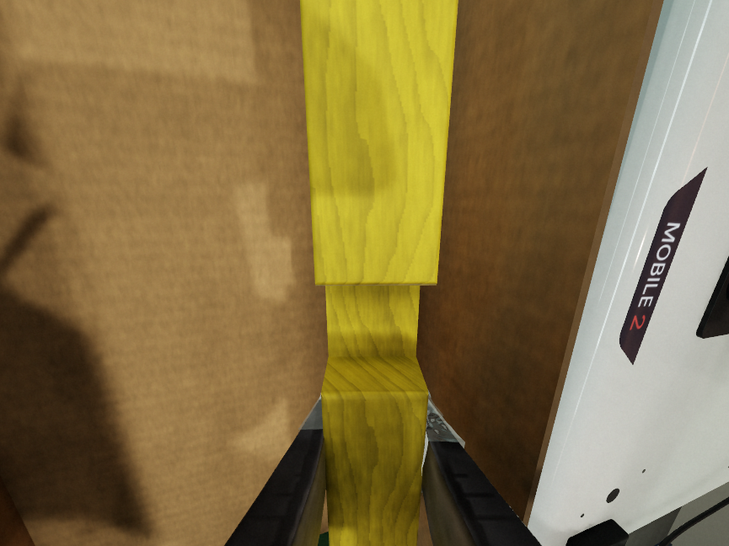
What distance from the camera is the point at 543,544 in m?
0.269

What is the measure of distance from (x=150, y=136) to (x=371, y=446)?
11.3 cm

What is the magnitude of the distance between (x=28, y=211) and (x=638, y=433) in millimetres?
443

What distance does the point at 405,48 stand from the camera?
48 mm

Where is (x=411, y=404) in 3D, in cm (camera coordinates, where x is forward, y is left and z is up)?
(6.5, -1.1, -3.2)

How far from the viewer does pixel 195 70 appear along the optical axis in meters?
0.088

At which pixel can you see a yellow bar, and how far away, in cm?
[357,159], 5.2 cm

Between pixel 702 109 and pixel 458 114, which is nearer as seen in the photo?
pixel 458 114

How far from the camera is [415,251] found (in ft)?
0.184

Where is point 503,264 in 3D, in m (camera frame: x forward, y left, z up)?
(0.074, -0.037, 0.002)

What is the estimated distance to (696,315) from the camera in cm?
24.0

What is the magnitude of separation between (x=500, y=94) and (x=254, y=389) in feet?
0.449

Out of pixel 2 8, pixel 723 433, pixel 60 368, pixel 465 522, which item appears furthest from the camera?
pixel 723 433

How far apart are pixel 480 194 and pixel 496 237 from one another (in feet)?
0.045

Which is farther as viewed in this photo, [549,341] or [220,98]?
[220,98]

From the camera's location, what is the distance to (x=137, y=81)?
8.4 cm

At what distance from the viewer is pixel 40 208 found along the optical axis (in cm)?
8.3

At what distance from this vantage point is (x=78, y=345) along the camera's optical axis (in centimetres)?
9.4
